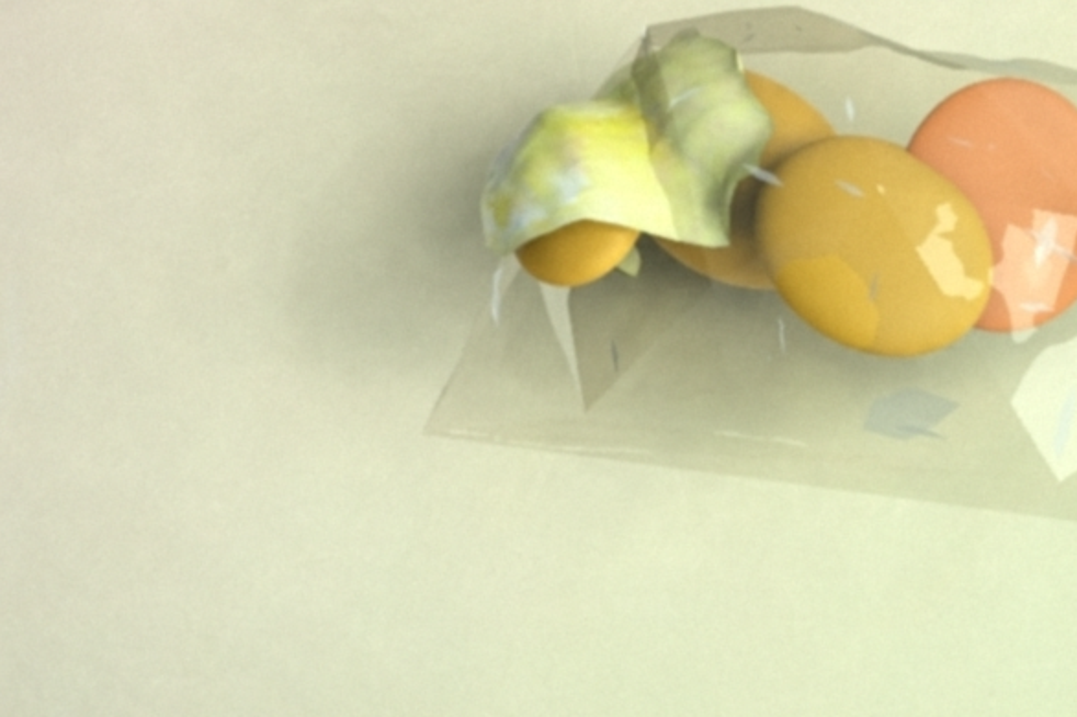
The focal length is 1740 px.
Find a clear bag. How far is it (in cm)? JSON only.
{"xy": [1074, 339], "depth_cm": 39.7}
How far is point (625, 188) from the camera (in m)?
0.41
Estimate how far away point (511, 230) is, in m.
0.42
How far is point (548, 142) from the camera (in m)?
0.42
